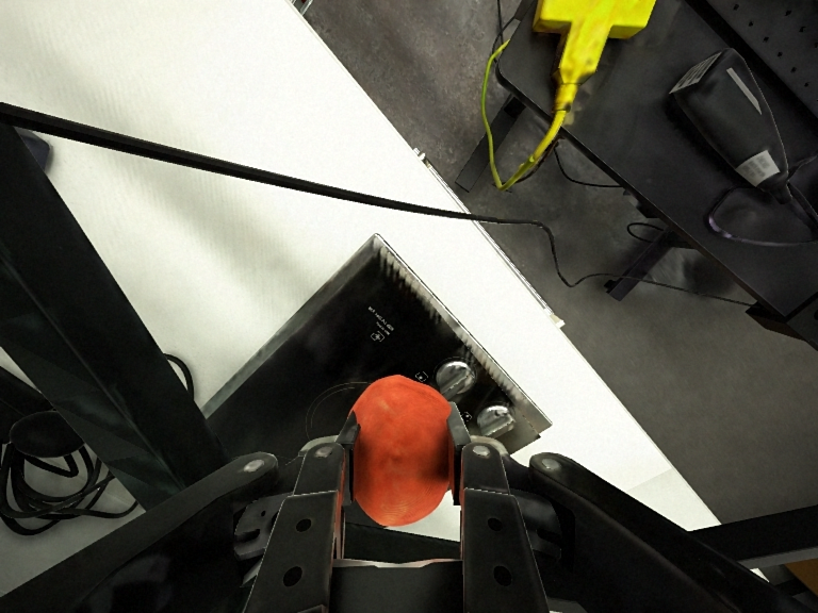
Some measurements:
Exceeds 74 mm in width: the red-orange lumpy ball? (yes/no)
Answer: No.
Which one's nearer, the red-orange lumpy ball or the hob knob at column 450, row 374?
Answer: Comparing the red-orange lumpy ball with the hob knob at column 450, row 374, the nearer to the camera is the red-orange lumpy ball.
